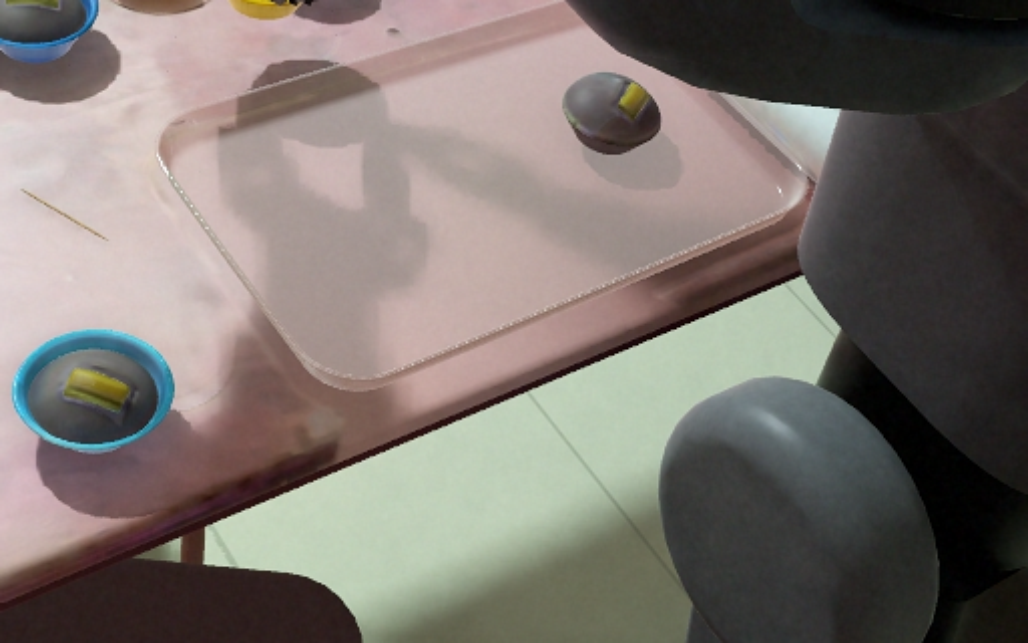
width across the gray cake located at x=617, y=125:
2 inches
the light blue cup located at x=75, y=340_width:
3 inches
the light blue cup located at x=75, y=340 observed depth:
31 inches
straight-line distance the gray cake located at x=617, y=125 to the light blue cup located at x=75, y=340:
14 inches
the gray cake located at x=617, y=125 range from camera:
38 inches
